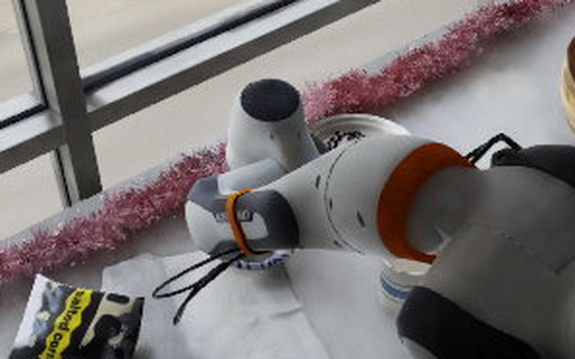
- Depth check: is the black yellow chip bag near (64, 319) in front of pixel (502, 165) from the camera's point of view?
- no
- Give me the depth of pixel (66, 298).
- Pixel (66, 298) sits about 1.18 m away.
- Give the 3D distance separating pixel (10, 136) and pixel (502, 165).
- They're about 0.92 m apart.
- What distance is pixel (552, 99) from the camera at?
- 1.58 m.
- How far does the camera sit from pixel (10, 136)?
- I'd estimate 1.40 m.
